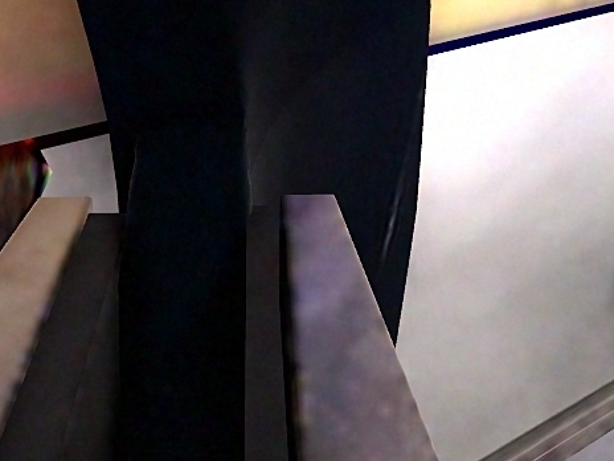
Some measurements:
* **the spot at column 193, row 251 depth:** 2.4 inches.
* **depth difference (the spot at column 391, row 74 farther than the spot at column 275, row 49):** 1.3 inches.
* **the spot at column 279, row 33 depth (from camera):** 3.3 inches.
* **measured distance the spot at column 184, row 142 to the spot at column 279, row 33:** 0.8 inches.
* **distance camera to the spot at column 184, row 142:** 2.6 inches.
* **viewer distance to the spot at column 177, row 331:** 2.4 inches.
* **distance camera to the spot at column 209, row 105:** 2.7 inches.
